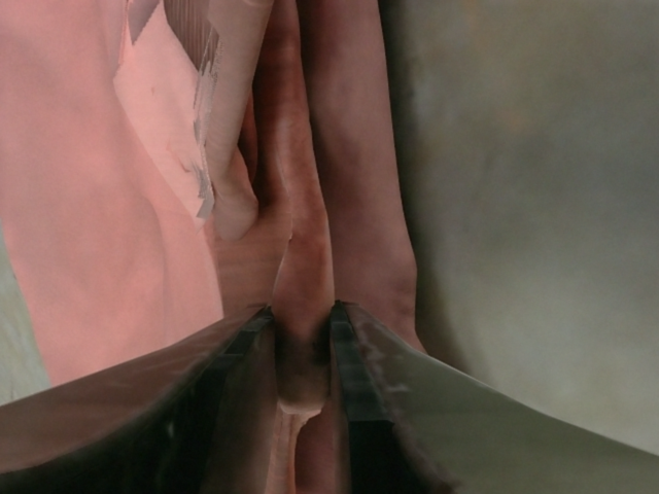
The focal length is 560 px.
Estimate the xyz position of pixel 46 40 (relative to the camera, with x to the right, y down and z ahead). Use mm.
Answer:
(-73, -53, 144)

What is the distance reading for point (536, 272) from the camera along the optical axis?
0.120 m

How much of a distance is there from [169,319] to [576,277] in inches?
3.82

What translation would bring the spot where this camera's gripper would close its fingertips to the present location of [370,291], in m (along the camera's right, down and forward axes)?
(0.014, 0.003, 0.031)

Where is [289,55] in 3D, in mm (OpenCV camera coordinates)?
(-8, -38, 110)

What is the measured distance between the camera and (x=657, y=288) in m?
0.108

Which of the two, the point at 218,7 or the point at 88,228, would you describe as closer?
the point at 218,7

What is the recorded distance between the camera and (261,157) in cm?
11.5

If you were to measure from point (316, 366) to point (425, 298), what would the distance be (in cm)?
5.7

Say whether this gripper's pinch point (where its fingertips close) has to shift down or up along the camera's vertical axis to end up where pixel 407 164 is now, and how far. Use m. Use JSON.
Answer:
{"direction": "up", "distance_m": 0.026}

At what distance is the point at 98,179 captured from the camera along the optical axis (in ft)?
0.499

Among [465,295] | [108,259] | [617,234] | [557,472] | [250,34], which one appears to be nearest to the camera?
[557,472]

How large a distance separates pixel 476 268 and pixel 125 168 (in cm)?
9.2

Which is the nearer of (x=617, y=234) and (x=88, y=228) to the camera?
(x=617, y=234)

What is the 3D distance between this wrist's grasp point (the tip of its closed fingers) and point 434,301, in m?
0.049

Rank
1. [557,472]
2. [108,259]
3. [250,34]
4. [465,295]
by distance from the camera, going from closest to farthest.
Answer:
[557,472] → [250,34] → [465,295] → [108,259]

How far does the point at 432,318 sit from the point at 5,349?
0.225m

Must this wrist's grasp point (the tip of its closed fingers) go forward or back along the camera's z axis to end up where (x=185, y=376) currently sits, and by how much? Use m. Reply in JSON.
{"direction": "back", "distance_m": 0.046}

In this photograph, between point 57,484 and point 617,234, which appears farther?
point 617,234

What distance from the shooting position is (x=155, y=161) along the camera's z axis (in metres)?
0.127

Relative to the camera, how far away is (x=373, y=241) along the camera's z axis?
12.3cm

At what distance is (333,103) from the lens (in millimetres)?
114

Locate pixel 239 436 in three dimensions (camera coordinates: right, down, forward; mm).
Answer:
(-10, 21, 62)

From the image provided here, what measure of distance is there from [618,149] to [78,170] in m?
0.132

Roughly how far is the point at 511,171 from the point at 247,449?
0.079 metres

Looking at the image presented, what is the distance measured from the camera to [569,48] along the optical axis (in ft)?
0.343

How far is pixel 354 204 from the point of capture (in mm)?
120
